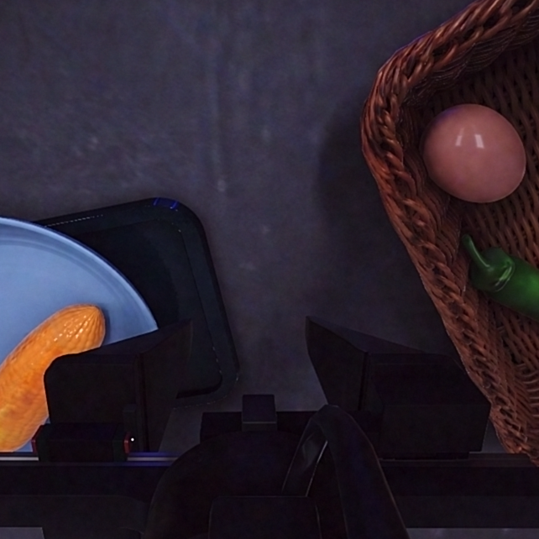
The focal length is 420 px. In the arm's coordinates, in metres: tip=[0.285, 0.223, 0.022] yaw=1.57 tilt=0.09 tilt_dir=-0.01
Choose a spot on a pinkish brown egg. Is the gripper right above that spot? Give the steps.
Pinkish brown egg: pixel (484, 158)
Spot straight below the gripper: (248, 251)
Error right in the image ≈ 0.109 m
Error up in the image ≈ 0.073 m
Image right, in the arm's axes = (cos(yaw), sin(yaw)) = (cos(1.57), sin(1.57)) = (0.001, 1.000)
Image up, in the arm's axes = (-sin(yaw), cos(yaw)) = (-1.000, 0.001)
Move = error right × image right + error up × image up = 0.109 × (0.001, 1.000) + 0.073 × (-1.000, 0.001) = (-0.073, 0.109) m
Target = tip + move = (0.285, 0.223) + (-0.073, 0.109) = (0.212, 0.332) m
Distance to move = √((-0.073)² + 0.109²) = 0.131 m
Lined up (within 0.02 m)? 0.131 ≥ 0.02, so no
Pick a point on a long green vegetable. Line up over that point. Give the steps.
Long green vegetable: pixel (523, 281)
Spot straight below the gripper: (248, 251)
Error right in the image ≈ 0.152 m
Error up in the image ≈ 0.002 m
Image right, in the arm's axes = (cos(yaw), sin(yaw)) = (cos(1.57), sin(1.57)) = (0.001, 1.000)
Image up, in the arm's axes = (-sin(yaw), cos(yaw)) = (-1.000, 0.001)
Move = error right × image right + error up × image up = 0.152 × (0.001, 1.000) + 0.002 × (-1.000, 0.001) = (-0.002, 0.152) m
Target = tip + move = (0.285, 0.223) + (-0.002, 0.152) = (0.283, 0.375) m
Distance to move = √((-0.002)² + 0.152²) = 0.152 m
Already lined up (within 0.02 m)? 0.152 ≥ 0.02, so no
